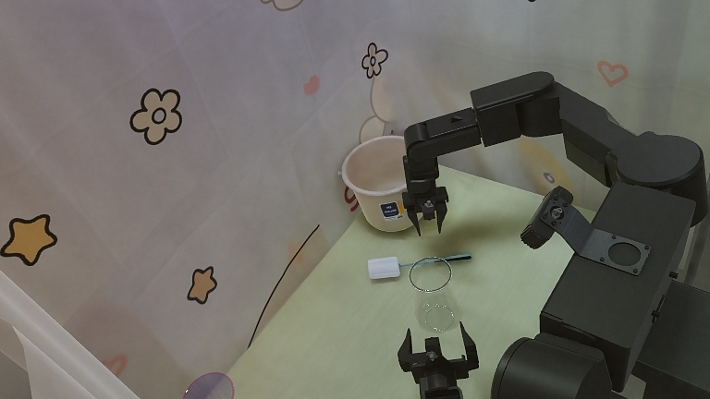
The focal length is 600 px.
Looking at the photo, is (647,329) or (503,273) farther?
(503,273)

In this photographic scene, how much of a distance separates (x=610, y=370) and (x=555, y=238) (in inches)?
27.97

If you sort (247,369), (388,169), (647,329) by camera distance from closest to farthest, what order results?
(647,329) < (247,369) < (388,169)

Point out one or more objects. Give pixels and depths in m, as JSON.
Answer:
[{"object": "sponge cup brush", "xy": [391, 269], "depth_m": 1.440}, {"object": "clear glass vase", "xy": [430, 285], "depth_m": 1.330}]

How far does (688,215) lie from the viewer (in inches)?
31.99

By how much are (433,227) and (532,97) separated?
485mm

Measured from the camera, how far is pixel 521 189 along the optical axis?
61.94 inches

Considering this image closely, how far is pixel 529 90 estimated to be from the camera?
3.866ft

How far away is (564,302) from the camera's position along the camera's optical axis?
765mm

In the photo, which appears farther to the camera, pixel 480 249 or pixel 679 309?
pixel 480 249

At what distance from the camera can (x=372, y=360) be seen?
4.352 ft

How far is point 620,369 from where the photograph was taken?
74.5 centimetres

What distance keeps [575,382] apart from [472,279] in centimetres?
73.1

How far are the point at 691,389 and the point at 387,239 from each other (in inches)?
34.21

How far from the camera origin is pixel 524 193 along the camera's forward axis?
1.562 m

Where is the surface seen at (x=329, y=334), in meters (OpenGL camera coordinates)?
(-0.059, -0.317, -1.398)

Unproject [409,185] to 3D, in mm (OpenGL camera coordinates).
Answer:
(120, 32, -1322)

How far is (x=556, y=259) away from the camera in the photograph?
140.2cm
